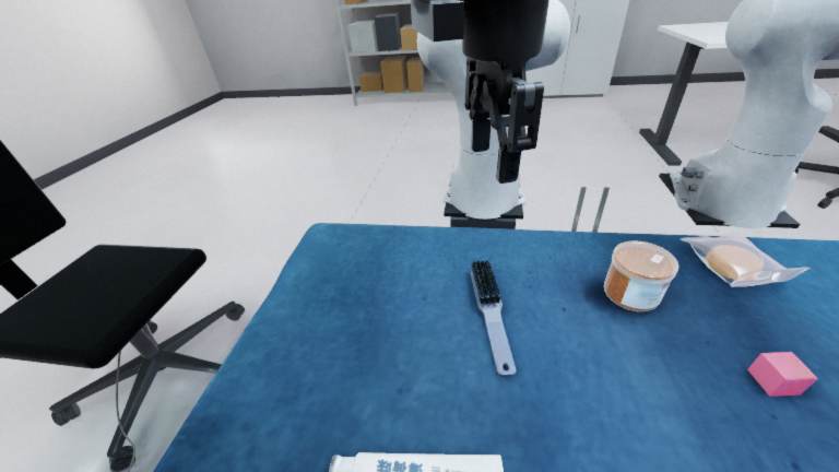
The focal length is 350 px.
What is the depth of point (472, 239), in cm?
70.4
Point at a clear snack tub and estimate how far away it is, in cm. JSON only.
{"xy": [649, 296], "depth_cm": 50.7}
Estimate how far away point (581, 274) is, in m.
0.604
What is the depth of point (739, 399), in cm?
42.0
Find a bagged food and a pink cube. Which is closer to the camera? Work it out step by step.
Bagged food: pixel (748, 261), depth ≈ 55.9 cm
Pink cube: pixel (770, 375), depth ≈ 41.6 cm
Comparison: 41.6 < 55.9
Closer: pink cube
